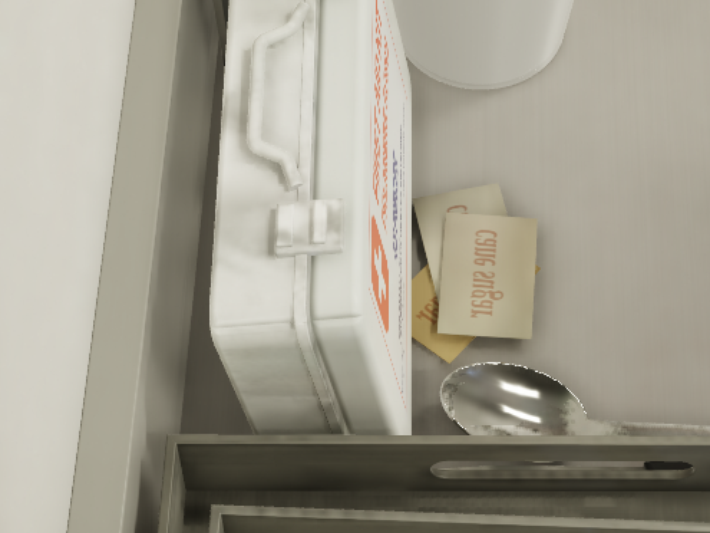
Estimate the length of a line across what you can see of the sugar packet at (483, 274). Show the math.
Real span ≈ 3.9 cm
Opposite edges: (441, 272), (534, 278)
Span in the image = √((534 − 441)² + (278 − 272)²) = 93 px
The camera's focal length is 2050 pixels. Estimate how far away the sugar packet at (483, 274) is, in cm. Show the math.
Distance from the camera = focal length × real span ÷ span in the image = 2050 × 3.9 ÷ 93 = 86.0 cm
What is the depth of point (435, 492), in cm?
76.4
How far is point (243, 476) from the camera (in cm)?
75.1
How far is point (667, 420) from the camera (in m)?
0.84
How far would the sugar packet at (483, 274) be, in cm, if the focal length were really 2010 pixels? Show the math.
Distance from the camera = focal length × real span ÷ span in the image = 2010 × 3.9 ÷ 93 = 84.3 cm
